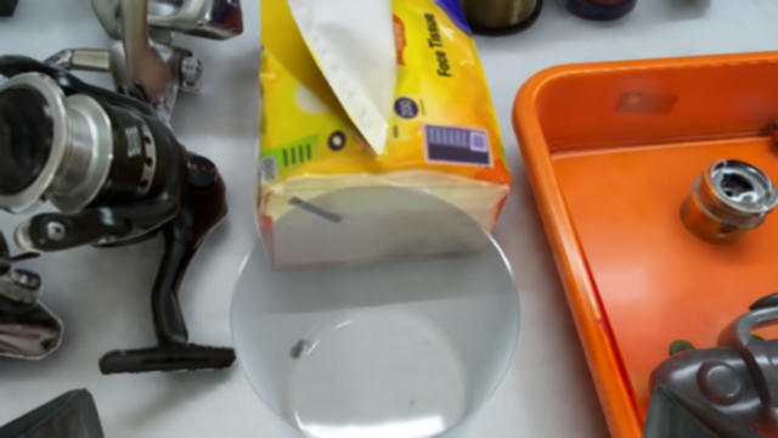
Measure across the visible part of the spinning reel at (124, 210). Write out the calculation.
Actual size ≈ 8.5 cm
Endpoints: (34, 215), (228, 205)
Apparent size = √((228 − 34)² + (215 − 205)²) = 194 px
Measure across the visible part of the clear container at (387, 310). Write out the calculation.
Actual size ≈ 8.5 cm
Endpoints: (230, 310), (519, 310)
Apparent size = 519 − 230 = 289 px
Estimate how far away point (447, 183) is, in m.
0.232
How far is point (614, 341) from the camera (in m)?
0.205
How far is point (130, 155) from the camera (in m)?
0.222
